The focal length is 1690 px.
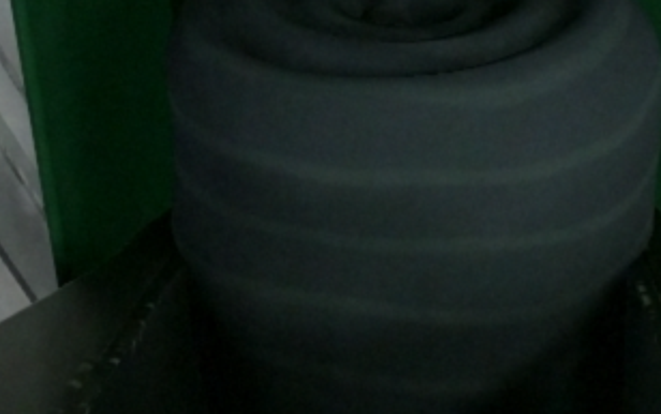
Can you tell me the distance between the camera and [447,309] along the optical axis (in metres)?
0.17

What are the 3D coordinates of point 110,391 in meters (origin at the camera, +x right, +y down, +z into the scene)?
(-0.020, 0.017, 0.160)

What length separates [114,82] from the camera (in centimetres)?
22.4

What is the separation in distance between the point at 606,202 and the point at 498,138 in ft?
0.05

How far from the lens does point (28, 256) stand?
0.32 m

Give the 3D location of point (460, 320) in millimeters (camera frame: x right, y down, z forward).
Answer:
(13, 12, 172)

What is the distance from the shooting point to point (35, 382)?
0.514 ft

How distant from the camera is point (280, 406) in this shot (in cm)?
18.2

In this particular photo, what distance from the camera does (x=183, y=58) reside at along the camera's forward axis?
0.18 meters

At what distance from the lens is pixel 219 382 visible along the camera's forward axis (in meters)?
0.19

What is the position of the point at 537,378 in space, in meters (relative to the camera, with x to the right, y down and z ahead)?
(0.022, 0.018, 0.179)

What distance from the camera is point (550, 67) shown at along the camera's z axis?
0.17 m

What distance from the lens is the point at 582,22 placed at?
173 mm
